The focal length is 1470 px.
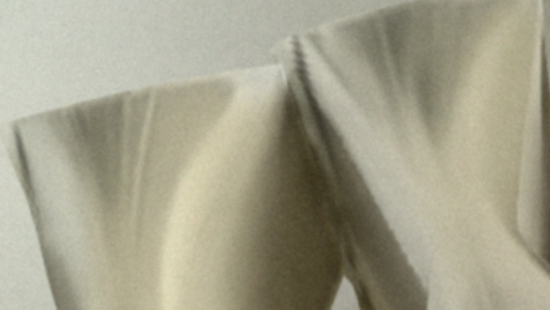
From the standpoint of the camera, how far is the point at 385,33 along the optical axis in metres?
0.429

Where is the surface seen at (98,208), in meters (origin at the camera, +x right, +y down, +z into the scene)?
(-0.049, 0.015, 0.410)

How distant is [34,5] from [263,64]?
0.146 m

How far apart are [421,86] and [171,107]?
0.073 metres

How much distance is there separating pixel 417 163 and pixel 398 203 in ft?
0.042

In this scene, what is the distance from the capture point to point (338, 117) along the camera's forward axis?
16.57 inches

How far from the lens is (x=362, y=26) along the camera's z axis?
433 mm

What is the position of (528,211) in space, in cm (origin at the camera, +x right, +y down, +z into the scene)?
(7.0, 1.6, 40.8)

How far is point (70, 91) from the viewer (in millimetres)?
751

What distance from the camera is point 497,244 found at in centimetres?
37.6

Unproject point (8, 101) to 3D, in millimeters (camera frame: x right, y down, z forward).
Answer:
(-137, -28, 757)

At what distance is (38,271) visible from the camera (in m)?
0.680

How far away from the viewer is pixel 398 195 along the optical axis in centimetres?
39.8

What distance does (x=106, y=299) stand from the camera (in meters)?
0.391

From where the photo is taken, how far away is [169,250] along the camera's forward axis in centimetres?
39.6
